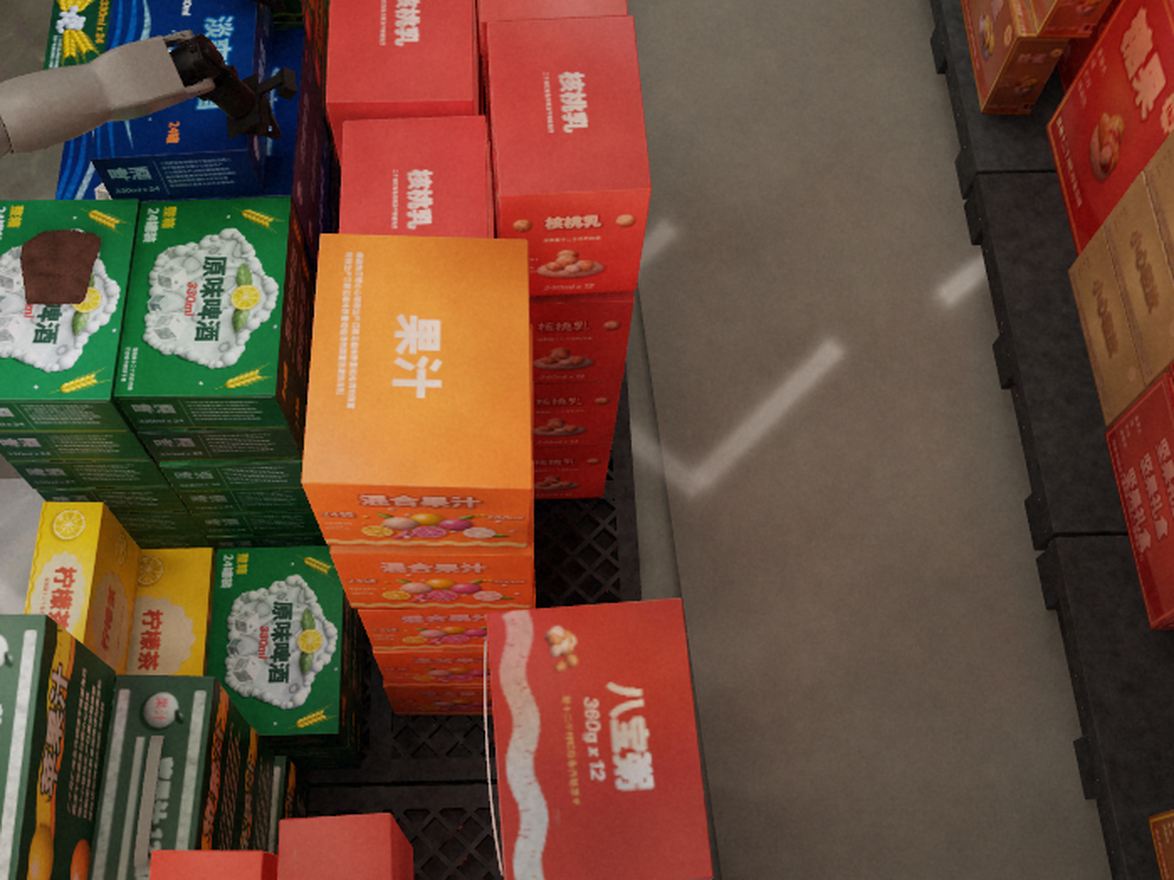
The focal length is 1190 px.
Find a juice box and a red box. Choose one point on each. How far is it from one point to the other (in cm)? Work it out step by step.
Juice box: pixel (185, 724), depth ≈ 183.1 cm
Red box: pixel (539, 108), depth ≈ 194.4 cm
Offset across the image ≈ 112.7 cm
Depth offset = 194.4 - 183.1 = 11.3 cm
Distance = √(offset across the image² + depth offset²) = √(112.7² + 11.3²) = 113.3 cm
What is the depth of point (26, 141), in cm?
176.0
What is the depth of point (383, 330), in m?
1.681
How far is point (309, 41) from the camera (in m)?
2.365
